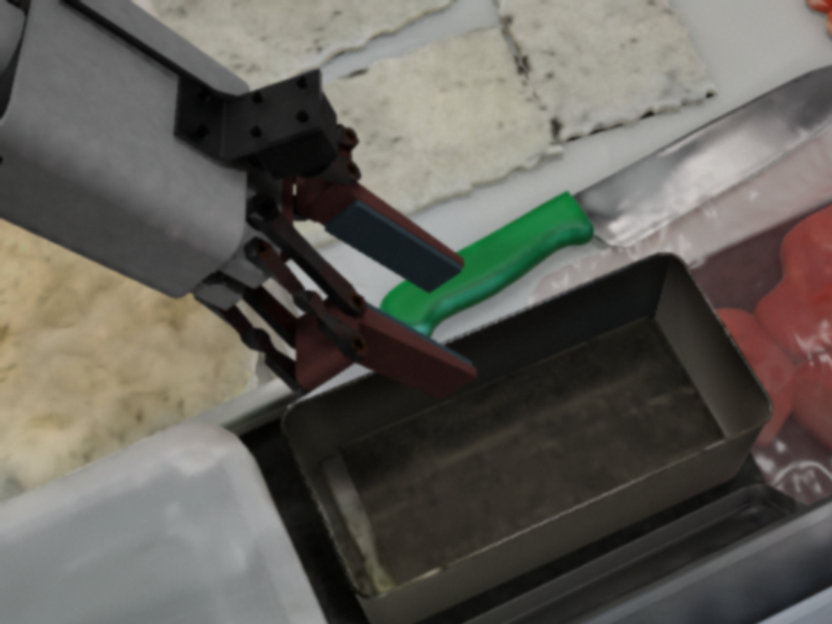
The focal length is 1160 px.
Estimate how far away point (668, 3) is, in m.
0.753
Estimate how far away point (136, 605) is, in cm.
49.1
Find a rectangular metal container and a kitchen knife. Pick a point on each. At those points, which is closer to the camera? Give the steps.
Rectangular metal container: at (343, 412), depth ≈ 59.3 cm
Kitchen knife: at (673, 189), depth ≈ 69.1 cm
Depths: 59.3 < 69.1
Answer: rectangular metal container
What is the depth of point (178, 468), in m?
0.516
